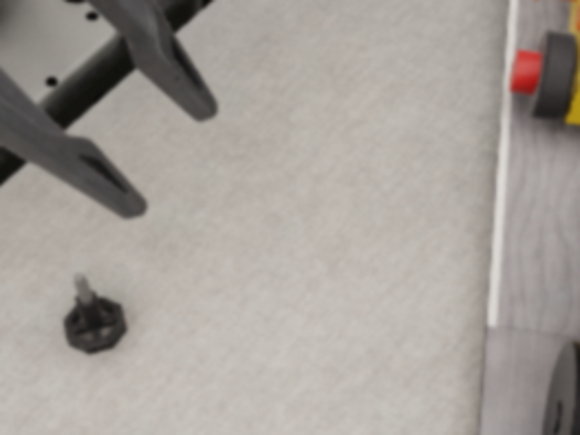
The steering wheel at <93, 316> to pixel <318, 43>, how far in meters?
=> 0.159 meters
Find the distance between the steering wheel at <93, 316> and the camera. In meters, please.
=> 0.409 meters
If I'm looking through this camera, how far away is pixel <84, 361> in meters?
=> 0.411 meters
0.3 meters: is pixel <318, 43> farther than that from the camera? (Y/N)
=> Y
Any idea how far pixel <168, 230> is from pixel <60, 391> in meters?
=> 0.073 meters
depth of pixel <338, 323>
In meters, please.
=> 0.415 meters
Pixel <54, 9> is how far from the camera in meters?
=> 0.818 meters
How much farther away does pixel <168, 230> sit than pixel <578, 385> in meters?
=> 0.106 meters
